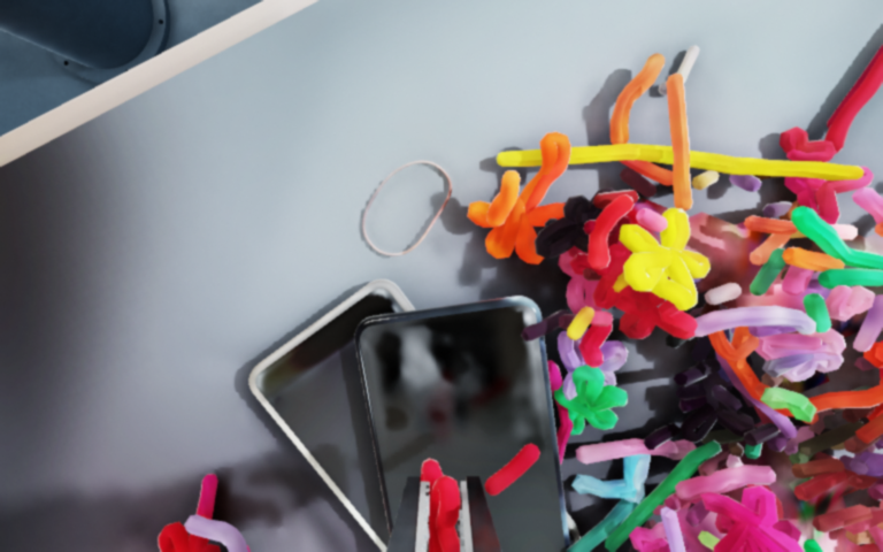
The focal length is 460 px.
**Which way is the orange flower @ (x=517, y=220) from the gripper, left or right?**
right

**Say which of the green flower @ (x=597, y=406) and the red pipe cleaner @ (x=834, y=133) is closer to the gripper's fingertips.**
the green flower

**Tell me the sideways offset of the bright yellow flower @ (x=681, y=292) relative to the end effector.**
right: 8.6 cm

**Point the gripper at the orange flower @ (x=517, y=220): going by the camera picture, up or down?**
up

**The orange flower @ (x=517, y=220): still ahead of the fingertips after they advance 2 cm in the direction they face? True or false?**
true

